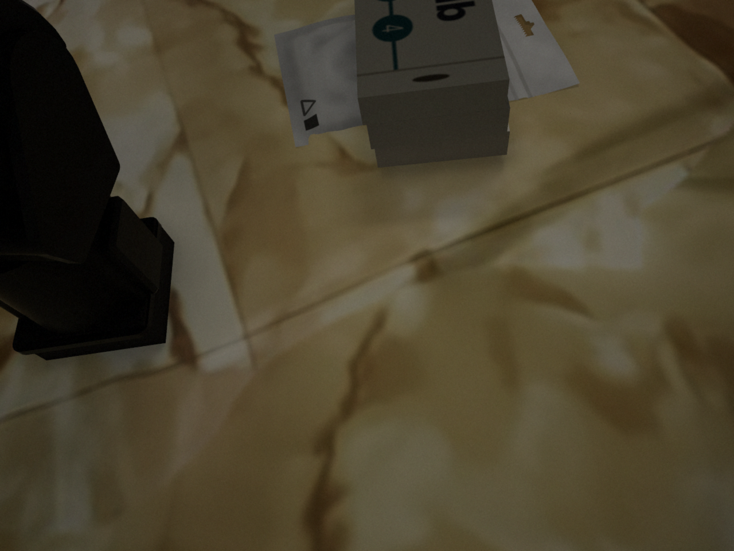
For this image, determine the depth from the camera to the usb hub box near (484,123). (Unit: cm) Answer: 26.9
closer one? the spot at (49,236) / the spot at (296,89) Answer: spot at (49,236)
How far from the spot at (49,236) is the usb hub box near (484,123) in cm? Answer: 19.3
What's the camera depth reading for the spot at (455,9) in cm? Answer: 27.3
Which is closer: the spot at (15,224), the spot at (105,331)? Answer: spot at (15,224)
